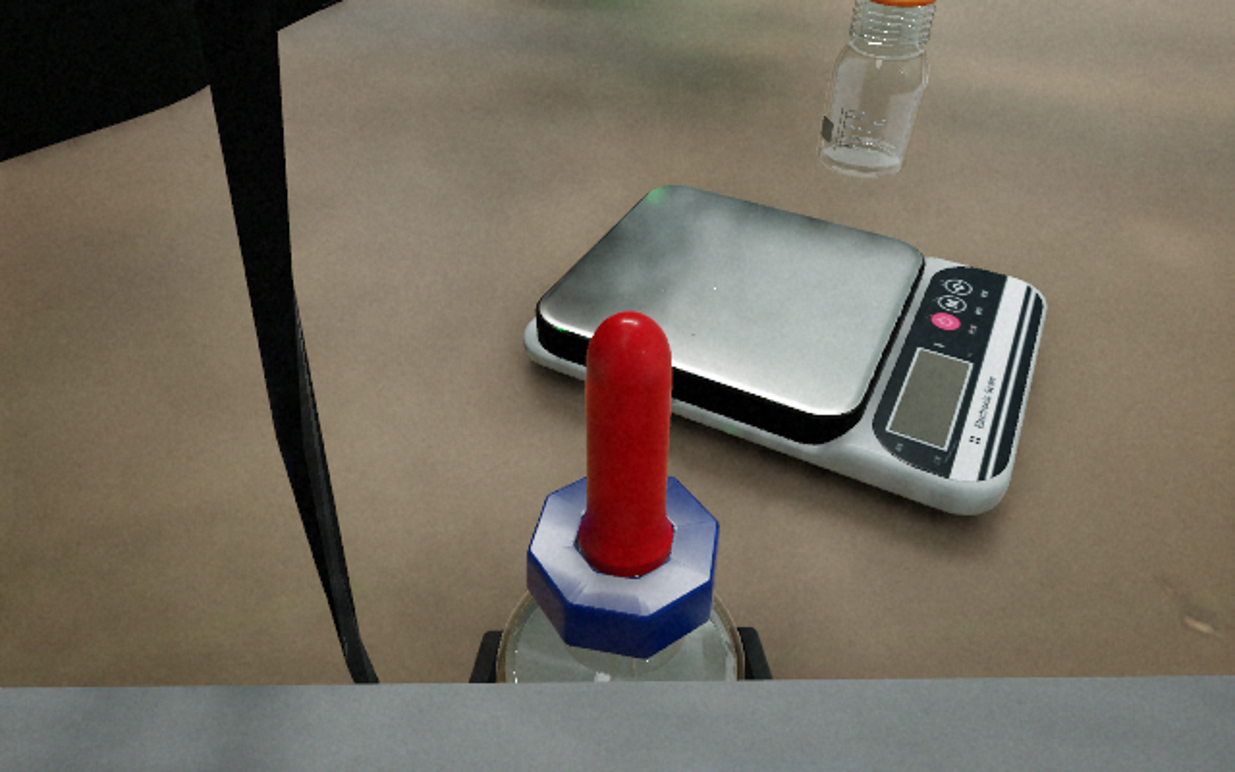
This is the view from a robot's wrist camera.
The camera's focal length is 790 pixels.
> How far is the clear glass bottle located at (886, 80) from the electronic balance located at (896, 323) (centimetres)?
Roughly 18.5 cm.
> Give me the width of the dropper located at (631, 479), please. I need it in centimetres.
That'd be about 1.3 cm.
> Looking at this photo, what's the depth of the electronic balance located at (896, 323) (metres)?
The camera is 0.326 m from the electronic balance located at (896, 323).
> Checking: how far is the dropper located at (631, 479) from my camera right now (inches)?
5.0 in.
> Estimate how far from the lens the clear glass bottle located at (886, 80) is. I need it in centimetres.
Estimated at 43.8 cm.
